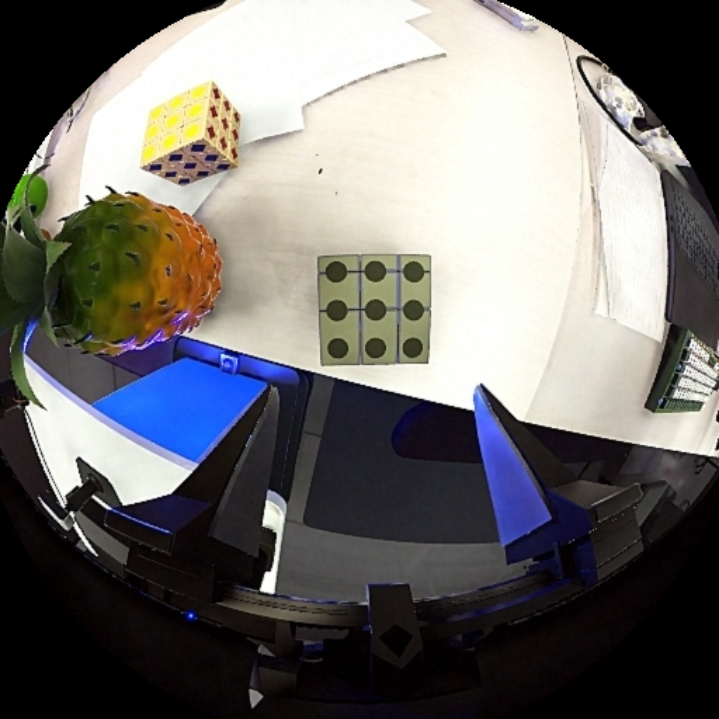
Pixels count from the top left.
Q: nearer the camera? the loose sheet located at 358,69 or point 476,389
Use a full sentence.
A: Of the two, the loose sheet located at 358,69 and point 476,389, the one nearest the camera is point 476,389.
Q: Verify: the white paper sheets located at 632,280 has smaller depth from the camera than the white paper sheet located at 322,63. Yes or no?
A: no
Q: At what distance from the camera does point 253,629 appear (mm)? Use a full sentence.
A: The camera depth at point 253,629 is 42 mm.
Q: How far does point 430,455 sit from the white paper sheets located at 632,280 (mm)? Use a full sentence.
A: The estimated distance from point 430,455 to the white paper sheets located at 632,280 is 498 mm.
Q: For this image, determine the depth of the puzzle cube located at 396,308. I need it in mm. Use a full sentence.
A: The photo places the puzzle cube located at 396,308 at a depth of 130 mm.
